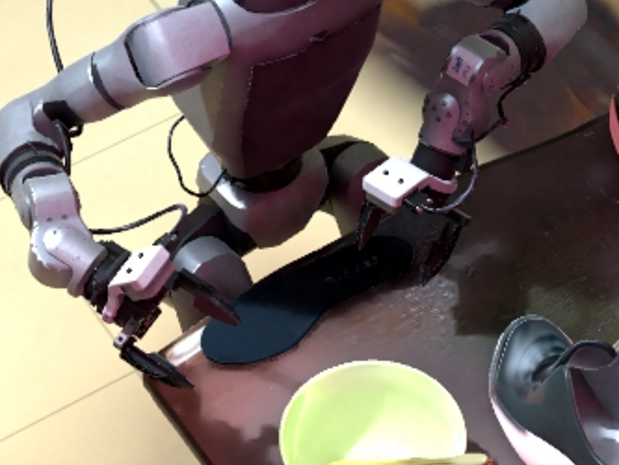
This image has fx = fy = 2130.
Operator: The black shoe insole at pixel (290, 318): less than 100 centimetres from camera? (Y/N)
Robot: N
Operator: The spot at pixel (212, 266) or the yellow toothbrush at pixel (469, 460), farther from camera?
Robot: spot at pixel (212, 266)
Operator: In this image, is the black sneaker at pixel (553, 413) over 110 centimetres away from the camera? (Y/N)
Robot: Y
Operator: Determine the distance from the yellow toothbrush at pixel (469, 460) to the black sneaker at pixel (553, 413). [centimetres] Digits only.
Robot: 10
